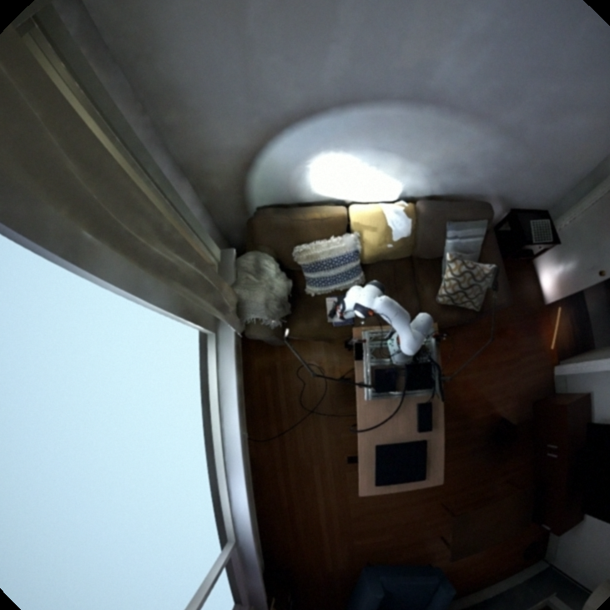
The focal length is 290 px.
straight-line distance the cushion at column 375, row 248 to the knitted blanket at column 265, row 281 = 0.85 m
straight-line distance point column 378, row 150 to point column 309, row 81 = 0.68 m
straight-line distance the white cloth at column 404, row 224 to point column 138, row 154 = 1.75 m
